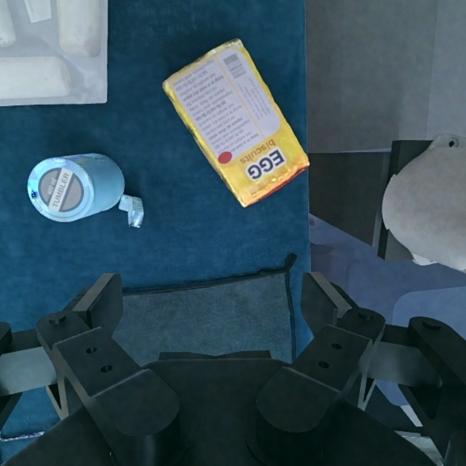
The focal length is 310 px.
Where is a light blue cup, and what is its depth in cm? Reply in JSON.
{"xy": [61, 176], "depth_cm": 31.7}
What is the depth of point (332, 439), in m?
0.060
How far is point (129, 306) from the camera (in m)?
0.460
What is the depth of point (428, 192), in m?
0.375
